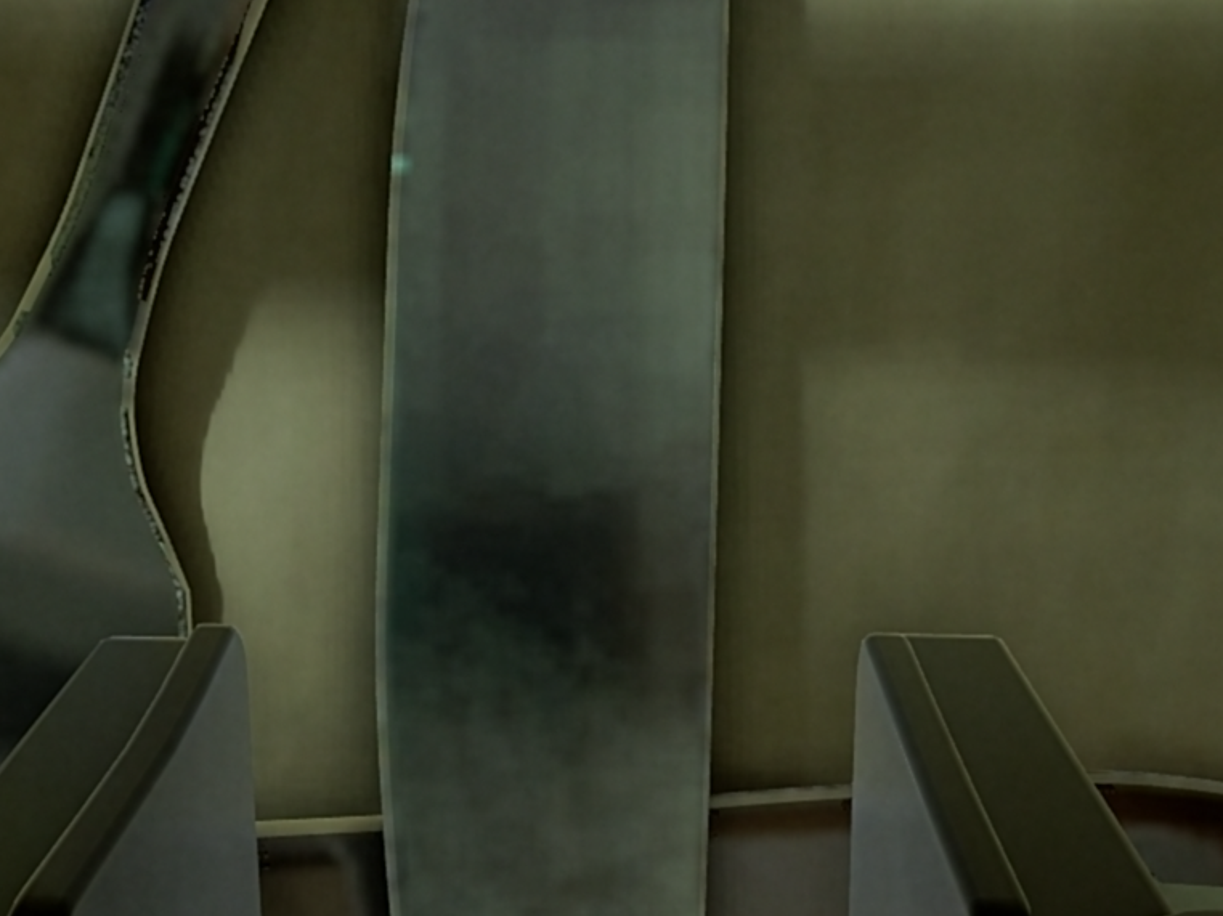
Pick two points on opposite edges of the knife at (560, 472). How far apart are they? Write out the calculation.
True size ≈ 2.1 cm
Edge pixels: (380, 468), (717, 477)
Size in the image = √((717 − 380)² + (477 − 468)²) = 337 px
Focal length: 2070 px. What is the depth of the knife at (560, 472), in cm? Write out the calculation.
Distance = focal length × true size / size in the image = 2070 × 2.1 / 337 = 12.9 cm
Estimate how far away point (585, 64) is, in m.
0.125
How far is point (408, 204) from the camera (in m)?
0.124
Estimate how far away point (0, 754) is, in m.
0.138
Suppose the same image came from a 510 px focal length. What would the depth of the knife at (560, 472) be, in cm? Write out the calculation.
Distance = focal length × true size / size in the image = 510 × 2.1 / 337 = 3.2 cm
